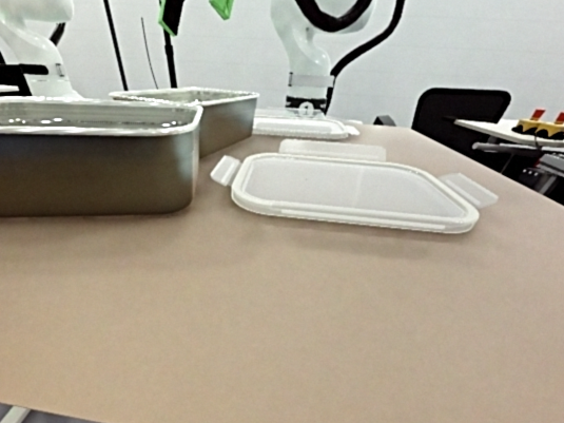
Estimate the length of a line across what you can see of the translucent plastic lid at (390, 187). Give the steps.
Physical size ≈ 23.3 cm
Edge pixels: (214, 169), (498, 198)
Apparent size = sqrt((498 - 214)^2 + (198 - 169)^2) = 285 px
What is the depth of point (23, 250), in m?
0.138
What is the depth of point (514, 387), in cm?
8.9
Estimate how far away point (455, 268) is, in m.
0.143
